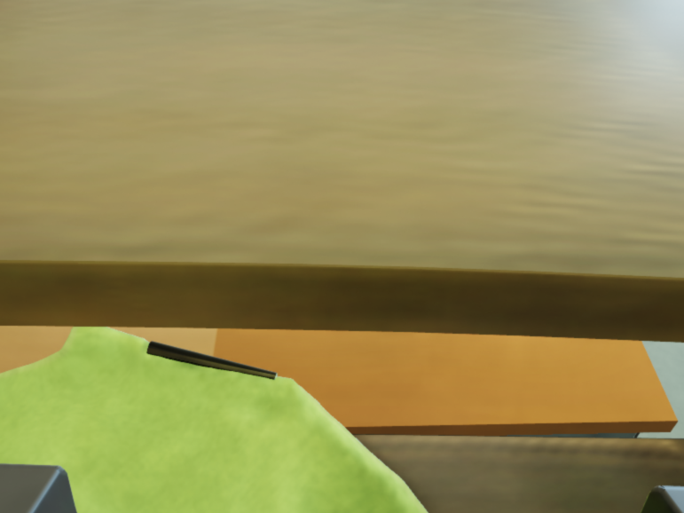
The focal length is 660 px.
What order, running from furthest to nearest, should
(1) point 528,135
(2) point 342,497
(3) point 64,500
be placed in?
(2) point 342,497 > (1) point 528,135 > (3) point 64,500

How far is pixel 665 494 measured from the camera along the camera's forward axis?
0.049 metres

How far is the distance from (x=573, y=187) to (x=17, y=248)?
94mm

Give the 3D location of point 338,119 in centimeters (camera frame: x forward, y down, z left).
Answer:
(13.3, -2.8, 0.1)

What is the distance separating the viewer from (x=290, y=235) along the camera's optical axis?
0.106 m

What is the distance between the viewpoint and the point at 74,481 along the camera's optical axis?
20.6 centimetres

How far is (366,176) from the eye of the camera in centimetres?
11.9

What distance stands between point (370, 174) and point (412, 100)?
29 mm

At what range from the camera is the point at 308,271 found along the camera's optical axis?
0.334 ft

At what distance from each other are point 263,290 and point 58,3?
113 millimetres

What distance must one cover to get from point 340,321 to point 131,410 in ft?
0.461

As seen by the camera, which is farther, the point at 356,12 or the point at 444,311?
the point at 356,12

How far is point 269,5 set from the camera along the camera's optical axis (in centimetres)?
17.4

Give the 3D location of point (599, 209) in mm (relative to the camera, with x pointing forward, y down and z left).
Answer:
(116, -8, -44)

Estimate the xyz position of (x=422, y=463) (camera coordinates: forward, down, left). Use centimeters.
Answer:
(22.0, 6.9, -2.7)

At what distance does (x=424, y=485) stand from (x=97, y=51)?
0.525 feet

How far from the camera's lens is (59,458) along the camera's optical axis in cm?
21.1

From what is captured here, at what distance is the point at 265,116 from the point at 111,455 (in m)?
0.136

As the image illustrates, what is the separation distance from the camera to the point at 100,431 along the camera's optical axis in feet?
0.712

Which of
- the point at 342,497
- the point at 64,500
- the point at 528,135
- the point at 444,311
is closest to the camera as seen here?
the point at 64,500

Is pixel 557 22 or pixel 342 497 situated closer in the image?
pixel 557 22

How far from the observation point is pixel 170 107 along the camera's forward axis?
134 mm
